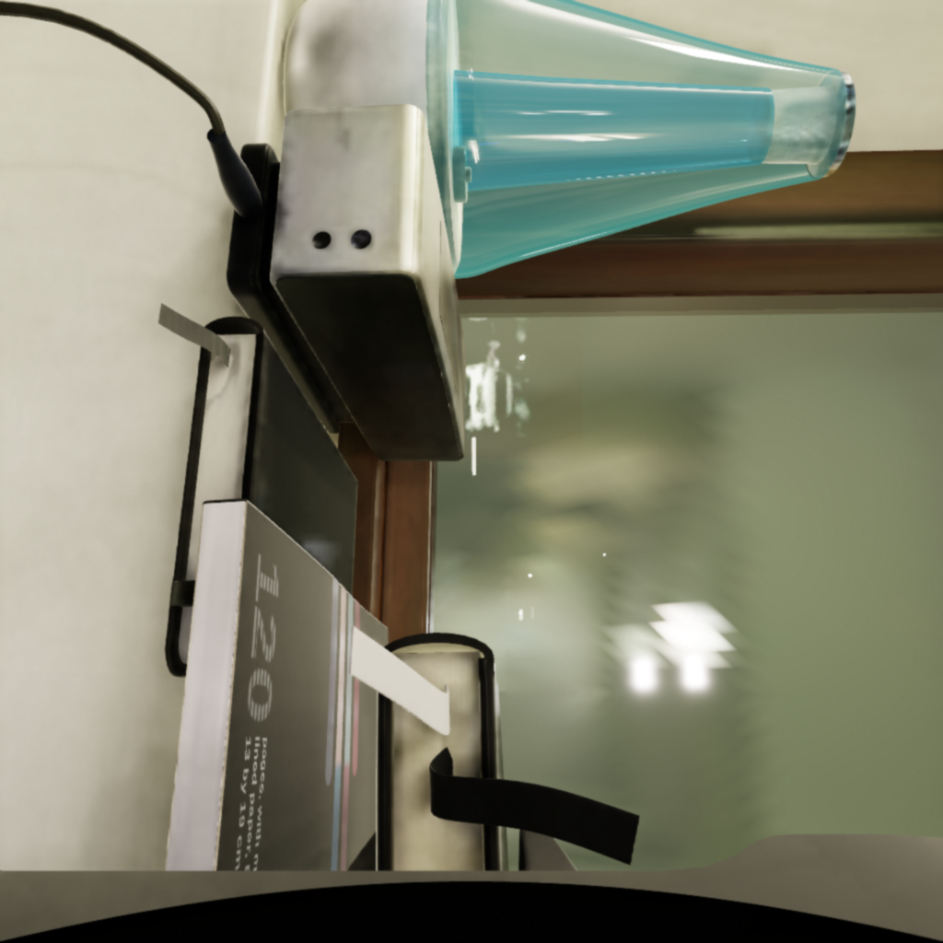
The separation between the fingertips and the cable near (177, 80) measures 198mm.
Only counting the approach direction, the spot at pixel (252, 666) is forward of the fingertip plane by 47mm.
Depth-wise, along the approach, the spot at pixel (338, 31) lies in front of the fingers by 206mm.
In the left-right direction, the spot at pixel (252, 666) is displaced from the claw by 44mm to the left.
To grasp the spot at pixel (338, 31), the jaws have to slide left.
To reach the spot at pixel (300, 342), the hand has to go left.
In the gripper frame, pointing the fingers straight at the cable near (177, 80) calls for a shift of 75mm to the left and 137mm up.
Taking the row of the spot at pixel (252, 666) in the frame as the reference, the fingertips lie below it.
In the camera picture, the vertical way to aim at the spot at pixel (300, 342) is up.
